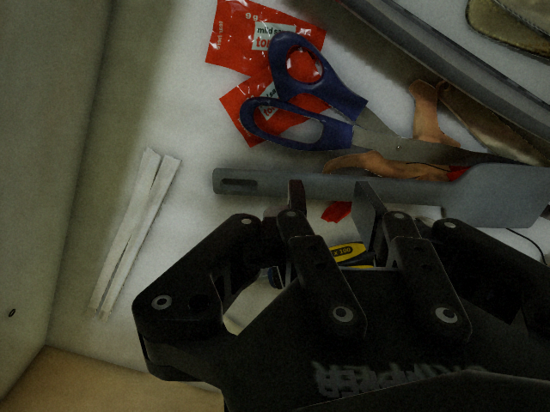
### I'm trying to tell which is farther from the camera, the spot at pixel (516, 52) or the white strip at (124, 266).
the white strip at (124, 266)

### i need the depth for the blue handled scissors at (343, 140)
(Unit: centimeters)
20.8 cm

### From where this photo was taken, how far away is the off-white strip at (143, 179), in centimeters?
23.6 cm

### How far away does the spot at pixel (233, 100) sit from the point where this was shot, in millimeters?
207 mm

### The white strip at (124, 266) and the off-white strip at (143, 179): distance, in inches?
3.7 in

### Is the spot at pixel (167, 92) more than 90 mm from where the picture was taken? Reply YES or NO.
YES

